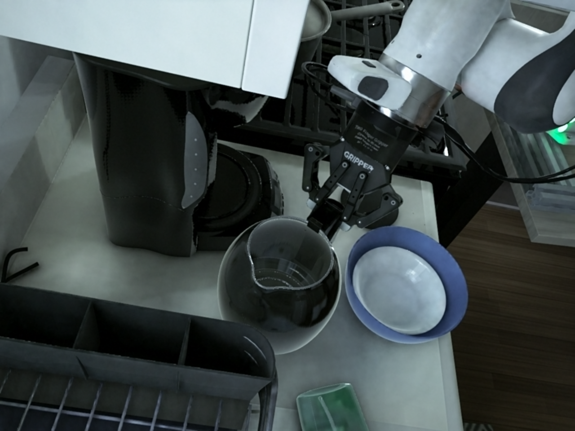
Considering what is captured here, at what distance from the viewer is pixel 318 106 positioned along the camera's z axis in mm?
874

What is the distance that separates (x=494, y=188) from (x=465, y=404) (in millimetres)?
806

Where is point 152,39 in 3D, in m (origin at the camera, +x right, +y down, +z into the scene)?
(-0.051, -0.067, 0.185)

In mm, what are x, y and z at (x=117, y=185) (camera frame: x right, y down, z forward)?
(-202, -36, 576)

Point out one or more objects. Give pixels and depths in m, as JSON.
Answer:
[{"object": "coffee pot", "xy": [299, 292], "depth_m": 0.519}, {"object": "dish rack", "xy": [90, 415], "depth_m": 0.488}, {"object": "cutlery caddy", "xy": [80, 346], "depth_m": 0.451}, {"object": "thin black bent rod", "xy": [21, 249], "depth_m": 0.605}, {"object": "steel saucepan", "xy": [375, 8], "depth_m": 0.906}]

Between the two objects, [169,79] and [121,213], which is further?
[121,213]

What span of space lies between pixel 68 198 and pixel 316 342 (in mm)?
408

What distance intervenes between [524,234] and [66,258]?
1.97m

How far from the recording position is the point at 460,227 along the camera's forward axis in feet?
4.33

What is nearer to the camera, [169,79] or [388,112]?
[169,79]

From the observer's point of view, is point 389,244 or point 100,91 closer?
point 100,91

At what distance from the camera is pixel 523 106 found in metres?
0.49

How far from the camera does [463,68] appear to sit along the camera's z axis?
54.9 cm

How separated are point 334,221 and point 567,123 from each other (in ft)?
0.89

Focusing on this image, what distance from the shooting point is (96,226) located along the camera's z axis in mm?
682

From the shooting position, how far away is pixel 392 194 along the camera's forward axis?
0.57 meters

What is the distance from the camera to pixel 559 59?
471 mm

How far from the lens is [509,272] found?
195.9 cm
